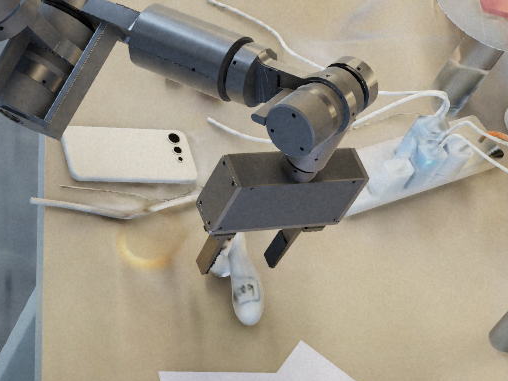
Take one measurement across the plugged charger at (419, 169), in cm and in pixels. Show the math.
Real span: about 6.9 cm
Opposite edges: (405, 188), (437, 145)
Apparent span = sqrt((437 - 405)^2 + (188 - 145)^2) = 54 px
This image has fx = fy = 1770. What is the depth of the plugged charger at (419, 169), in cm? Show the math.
Distance from the camera = focal length * real span / apparent span = 1770 * 6.9 / 54 = 226.2 cm
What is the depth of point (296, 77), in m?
1.735
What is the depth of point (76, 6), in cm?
184.3
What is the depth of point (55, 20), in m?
1.837
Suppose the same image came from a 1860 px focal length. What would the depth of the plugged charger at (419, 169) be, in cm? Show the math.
Distance from the camera = focal length * real span / apparent span = 1860 * 6.9 / 54 = 237.7 cm
